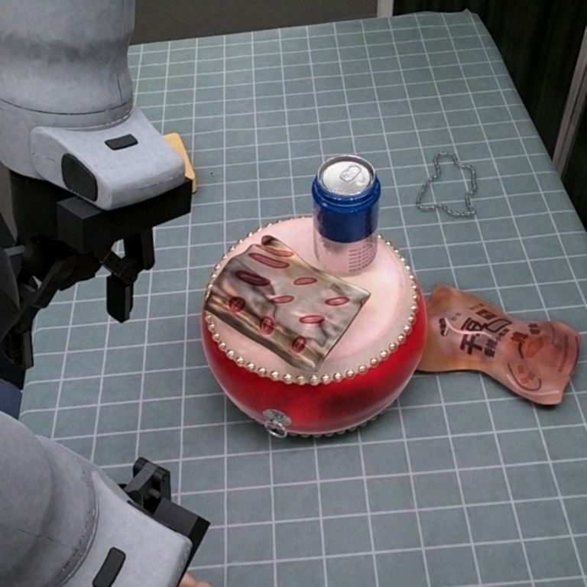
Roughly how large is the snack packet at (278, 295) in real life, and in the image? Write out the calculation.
True size ~ 13.2 cm
Edge pixels: (226, 262), (342, 336)
Size in the image = sqrt((342 - 226)**2 + (336 - 262)**2) = 138 px
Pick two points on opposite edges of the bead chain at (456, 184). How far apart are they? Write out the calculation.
True size ~ 6.8 cm
Edge pixels: (428, 179), (477, 188)
Size in the image = sqrt((477 - 428)**2 + (188 - 179)**2) = 50 px
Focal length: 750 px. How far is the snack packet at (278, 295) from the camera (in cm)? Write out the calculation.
Depth = focal length * true size / size in the image = 750 * 13.2 / 138 = 71.7 cm
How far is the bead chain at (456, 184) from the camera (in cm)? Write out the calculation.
Depth = focal length * true size / size in the image = 750 * 6.8 / 50 = 102.0 cm
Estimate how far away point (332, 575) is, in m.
0.710
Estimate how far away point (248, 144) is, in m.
1.117
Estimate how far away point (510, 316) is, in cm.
88.7
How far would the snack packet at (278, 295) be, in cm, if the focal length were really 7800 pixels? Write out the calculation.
Depth = focal length * true size / size in the image = 7800 * 13.2 / 138 = 746.1 cm
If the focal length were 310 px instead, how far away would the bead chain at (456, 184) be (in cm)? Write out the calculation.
Depth = focal length * true size / size in the image = 310 * 6.8 / 50 = 42.2 cm
